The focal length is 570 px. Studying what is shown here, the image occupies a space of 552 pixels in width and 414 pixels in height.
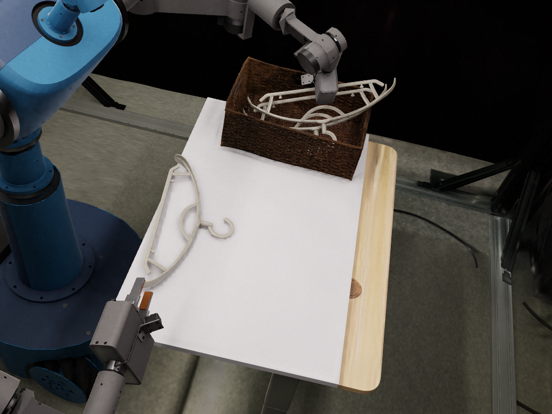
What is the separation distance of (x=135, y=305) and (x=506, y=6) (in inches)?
73.23

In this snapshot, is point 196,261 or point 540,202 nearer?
point 196,261

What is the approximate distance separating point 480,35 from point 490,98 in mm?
307

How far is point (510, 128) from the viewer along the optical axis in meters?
2.52

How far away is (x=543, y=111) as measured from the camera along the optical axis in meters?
2.40

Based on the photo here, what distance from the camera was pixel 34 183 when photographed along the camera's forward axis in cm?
135.0

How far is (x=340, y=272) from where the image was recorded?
1339 mm

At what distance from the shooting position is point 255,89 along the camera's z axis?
5.625 ft

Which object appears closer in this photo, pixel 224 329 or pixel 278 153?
pixel 224 329

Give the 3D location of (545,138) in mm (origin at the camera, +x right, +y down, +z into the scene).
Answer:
(1000, -253, 2096)

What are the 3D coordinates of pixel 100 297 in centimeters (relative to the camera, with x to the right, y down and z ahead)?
(-50.8, 26.2, 163.7)

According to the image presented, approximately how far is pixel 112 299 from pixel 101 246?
0.84 m

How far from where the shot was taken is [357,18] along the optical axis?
2233 mm

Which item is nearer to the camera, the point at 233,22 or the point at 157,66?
the point at 233,22

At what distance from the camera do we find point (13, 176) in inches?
51.79

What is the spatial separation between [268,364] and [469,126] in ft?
5.87

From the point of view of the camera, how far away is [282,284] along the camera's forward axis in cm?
129.5

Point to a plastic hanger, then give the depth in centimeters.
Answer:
[298, 121], 155.2 centimeters
